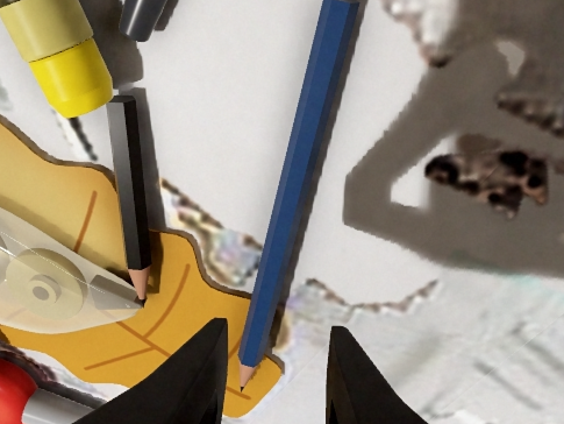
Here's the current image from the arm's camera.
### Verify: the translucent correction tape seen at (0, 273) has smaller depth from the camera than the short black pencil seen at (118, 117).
no

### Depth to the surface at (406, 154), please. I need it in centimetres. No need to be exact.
14 centimetres

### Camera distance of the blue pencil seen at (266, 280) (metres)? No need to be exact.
0.16 metres

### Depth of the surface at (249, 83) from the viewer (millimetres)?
140 millimetres

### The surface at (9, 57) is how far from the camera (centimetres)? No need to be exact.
15 centimetres

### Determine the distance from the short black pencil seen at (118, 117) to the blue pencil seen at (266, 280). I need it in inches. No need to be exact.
2 inches

